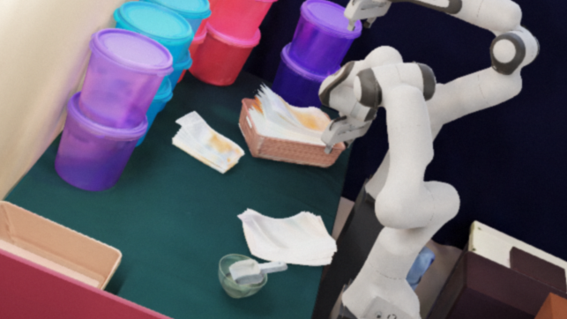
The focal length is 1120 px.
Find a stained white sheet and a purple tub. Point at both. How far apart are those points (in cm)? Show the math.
Stained white sheet: at (203, 132), depth ≈ 329.6 cm
Purple tub: at (102, 97), depth ≈ 281.8 cm
Difference in the image plane ≈ 22.8 cm
Depth difference = 329.6 - 281.8 = 47.8 cm
Distance = sqrt(difference in the image plane^2 + depth difference^2) = sqrt(22.8^2 + 47.8^2) = 53.0 cm
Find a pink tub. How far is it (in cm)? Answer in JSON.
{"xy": [229, 9], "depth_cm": 359.7}
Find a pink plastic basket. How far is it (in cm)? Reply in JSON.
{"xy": [288, 150], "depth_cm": 341.6}
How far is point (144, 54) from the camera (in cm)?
287.9
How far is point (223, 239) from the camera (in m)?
2.95
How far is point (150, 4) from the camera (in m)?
3.17
